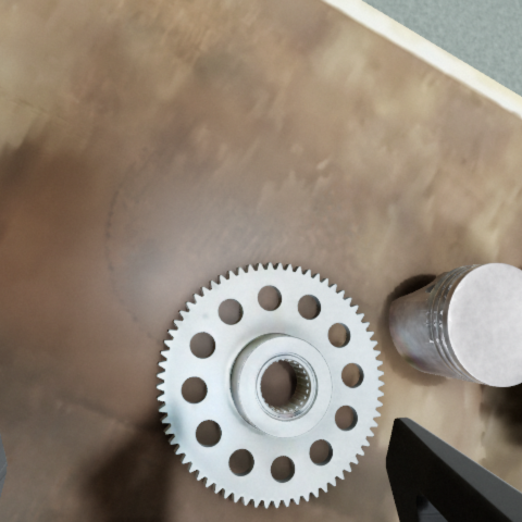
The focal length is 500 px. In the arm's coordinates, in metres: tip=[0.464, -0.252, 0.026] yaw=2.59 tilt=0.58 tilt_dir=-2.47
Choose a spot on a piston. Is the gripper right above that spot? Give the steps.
Piston: pixel (461, 337)
Spot straight below the gripper: (141, 375)
Offset right in the picture ≈ 0.124 m
Offset up in the picture ≈ 0.015 m
Picture right, in the arm's axes = (cos(yaw), sin(yaw)) = (cos(2.59), sin(2.59)) = (-0.852, 0.524)
Picture up, in the arm's axes = (-sin(yaw), cos(yaw)) = (-0.524, -0.852)
Move = offset right × picture right + offset up × picture up = 0.124 × (-0.852, 0.524) + 0.015 × (-0.524, -0.852) = (-0.114, 0.052) m
New position = tip + move = (0.464, -0.252) + (-0.114, 0.052) = (0.350, -0.200) m
Distance to move = √((-0.114)² + 0.052²) = 0.125 m
Lined up (within 0.02 m)? 0.125 ≥ 0.02, so no
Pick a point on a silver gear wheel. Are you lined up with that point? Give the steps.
Silver gear wheel: pixel (318, 407)
Spot straight below the gripper: (141, 375)
Offset right in the picture ≈ 0.073 m
Offset up in the picture ≈ -0.014 m
Picture right, in the arm's axes = (cos(yaw), sin(yaw)) = (cos(2.59), sin(2.59)) = (-0.852, 0.524)
Picture up, in the arm's axes = (-sin(yaw), cos(yaw)) = (-0.524, -0.852)
Move = offset right × picture right + offset up × picture up = 0.073 × (-0.852, 0.524) + (-0.014) × (-0.524, -0.852) = (-0.055, 0.050) m
New position = tip + move = (0.464, -0.252) + (-0.055, 0.050) = (0.409, -0.202) m
Distance to move = √((-0.055)² + 0.050²) = 0.074 m
Lined up (within 0.02 m)? 0.074 ≥ 0.02, so no
